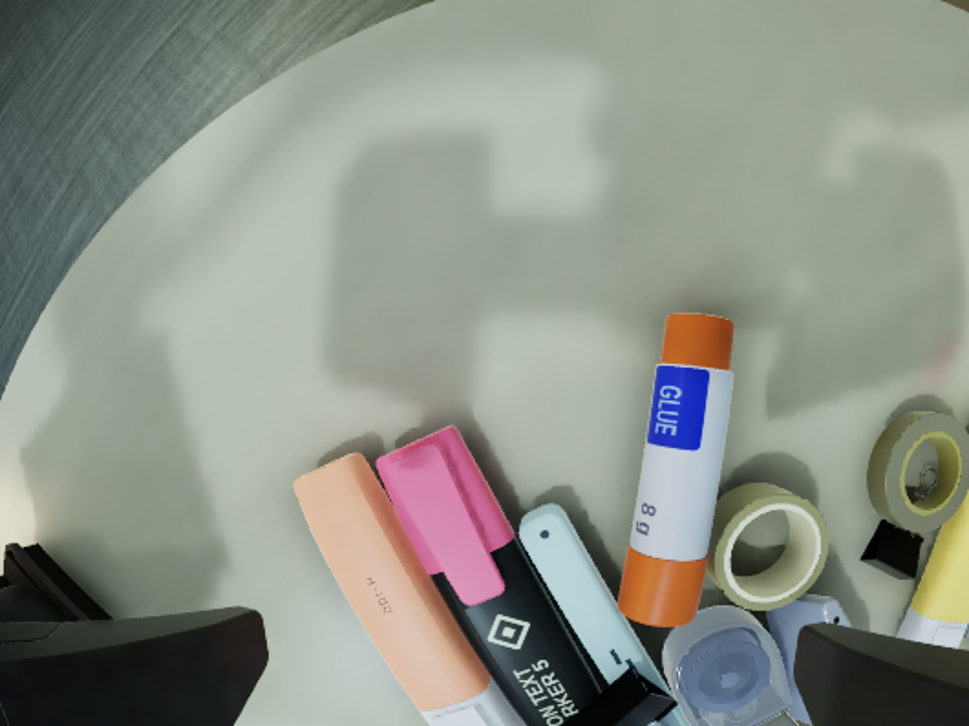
Let's figure out how wide the glue stick @ (692, 416) is. Answer in millimetres. Answer in a sentence. -> My estimate is 20 mm.
Estimate the distance from the camera to the pink capped marker @ (549, 683). Answer in millimetres. Tell me briefly. -> Maybe 120 mm.
the depth at the glue stick @ (692, 416) (millimetres)? Tell me briefly. -> Approximately 126 mm.
